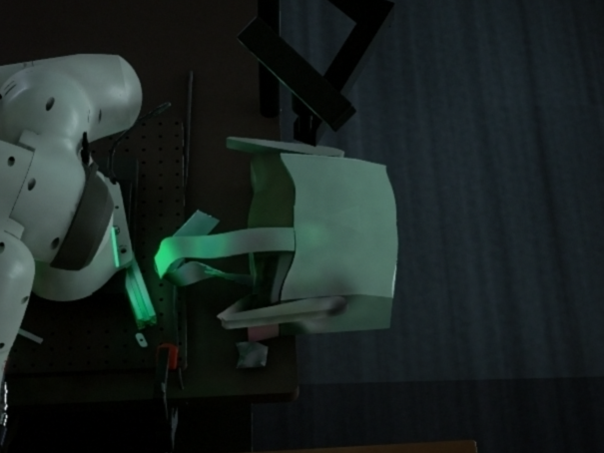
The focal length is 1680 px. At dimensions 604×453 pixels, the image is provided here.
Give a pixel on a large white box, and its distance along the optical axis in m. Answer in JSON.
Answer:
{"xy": [331, 211], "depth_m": 2.366}

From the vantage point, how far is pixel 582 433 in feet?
10.429

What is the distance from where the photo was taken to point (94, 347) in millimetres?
2333

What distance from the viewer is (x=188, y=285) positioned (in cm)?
241.4

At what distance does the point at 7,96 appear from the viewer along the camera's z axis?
185.1 centimetres

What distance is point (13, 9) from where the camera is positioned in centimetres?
274.9

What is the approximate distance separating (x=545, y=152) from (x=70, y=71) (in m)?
1.777

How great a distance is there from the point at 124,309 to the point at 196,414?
0.715 m

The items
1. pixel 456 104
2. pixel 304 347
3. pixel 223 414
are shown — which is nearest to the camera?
pixel 223 414

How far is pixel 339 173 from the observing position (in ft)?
7.926

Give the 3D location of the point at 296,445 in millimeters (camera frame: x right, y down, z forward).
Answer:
(-11, 412, 3159)

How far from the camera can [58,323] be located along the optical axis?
2357mm

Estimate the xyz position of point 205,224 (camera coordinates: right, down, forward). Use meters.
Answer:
(-0.139, -0.004, 2.413)

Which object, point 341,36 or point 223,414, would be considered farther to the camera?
point 341,36

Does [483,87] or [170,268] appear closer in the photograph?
[170,268]

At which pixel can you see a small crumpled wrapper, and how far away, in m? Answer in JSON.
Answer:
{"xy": [258, 352], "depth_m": 2.330}

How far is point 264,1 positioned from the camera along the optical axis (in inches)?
94.90

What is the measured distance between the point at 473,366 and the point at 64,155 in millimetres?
1597

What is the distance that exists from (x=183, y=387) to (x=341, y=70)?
51.1 centimetres
